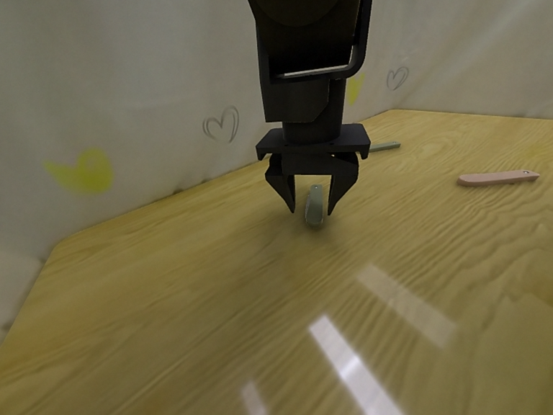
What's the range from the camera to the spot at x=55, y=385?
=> 0.14 m.
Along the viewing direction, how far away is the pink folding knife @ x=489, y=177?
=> 0.26 m.
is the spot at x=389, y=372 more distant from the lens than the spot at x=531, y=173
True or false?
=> False.
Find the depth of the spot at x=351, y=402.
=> 0.12 m.
